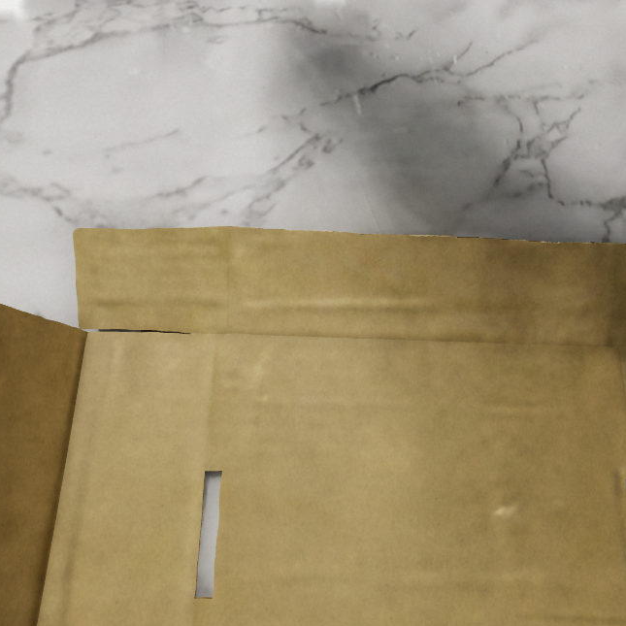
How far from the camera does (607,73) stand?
0.182 meters

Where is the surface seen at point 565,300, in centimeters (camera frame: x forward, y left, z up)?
(13.9, -6.9, 0.3)

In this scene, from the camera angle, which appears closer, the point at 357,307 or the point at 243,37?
the point at 357,307

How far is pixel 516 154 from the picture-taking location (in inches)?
6.68

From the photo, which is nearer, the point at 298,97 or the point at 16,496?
the point at 16,496

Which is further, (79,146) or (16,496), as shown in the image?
(79,146)

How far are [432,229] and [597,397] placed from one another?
0.220 ft

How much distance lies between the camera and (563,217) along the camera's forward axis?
161 mm

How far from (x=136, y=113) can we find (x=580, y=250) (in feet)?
0.488

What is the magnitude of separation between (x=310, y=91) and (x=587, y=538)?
0.160 metres

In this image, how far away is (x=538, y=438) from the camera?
0.133 metres

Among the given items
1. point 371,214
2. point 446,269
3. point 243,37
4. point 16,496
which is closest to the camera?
point 16,496

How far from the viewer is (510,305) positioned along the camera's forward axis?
0.139 meters

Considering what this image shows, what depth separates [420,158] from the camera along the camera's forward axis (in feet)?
0.557

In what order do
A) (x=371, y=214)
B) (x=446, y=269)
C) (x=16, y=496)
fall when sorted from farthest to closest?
(x=371, y=214) > (x=446, y=269) > (x=16, y=496)

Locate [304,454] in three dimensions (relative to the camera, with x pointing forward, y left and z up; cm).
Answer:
(13.2, 0.2, -3.6)

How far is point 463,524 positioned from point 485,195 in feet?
0.327

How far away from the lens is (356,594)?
0.122 m

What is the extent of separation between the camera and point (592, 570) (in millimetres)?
123

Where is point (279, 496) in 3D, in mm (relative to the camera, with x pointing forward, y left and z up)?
(130, 8, -46)

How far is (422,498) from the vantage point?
0.129 m

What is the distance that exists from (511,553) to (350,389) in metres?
0.056
